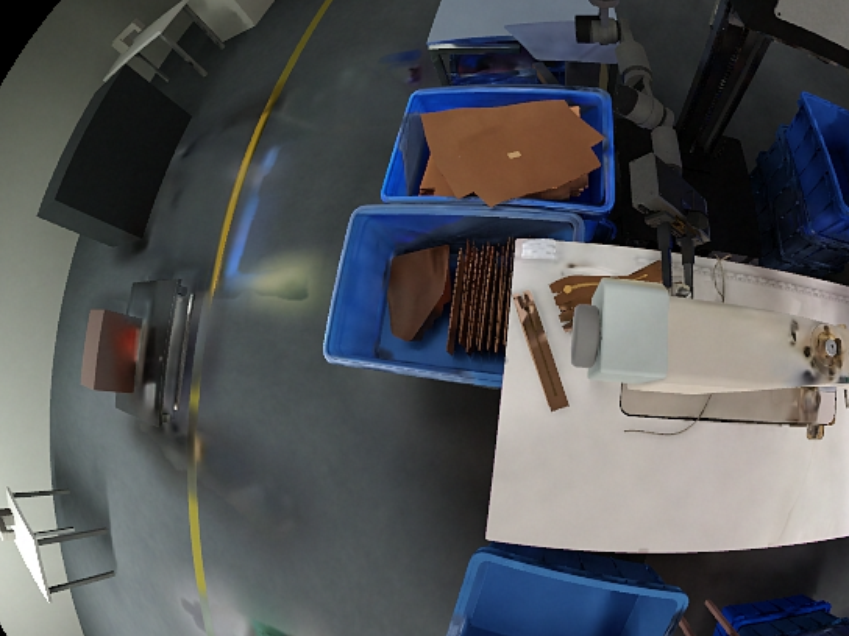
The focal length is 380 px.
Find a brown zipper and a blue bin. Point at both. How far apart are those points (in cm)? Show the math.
Brown zipper: at (543, 348), depth ≈ 61.5 cm
Blue bin: at (821, 145), depth ≈ 69.9 cm
Gap across the image ≈ 116.8 cm
Depth gap = 69.9 - 61.5 = 8.4 cm
Distance = √(gap across the image² + depth gap²) = √(116.8² + 8.4²) = 117.1 cm
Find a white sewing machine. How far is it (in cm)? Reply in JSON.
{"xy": [760, 365], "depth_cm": 35.9}
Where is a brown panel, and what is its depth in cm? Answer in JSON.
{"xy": [507, 156], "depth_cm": 76.4}
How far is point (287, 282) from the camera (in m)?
1.630
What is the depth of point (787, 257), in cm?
105.3
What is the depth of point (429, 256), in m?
0.882
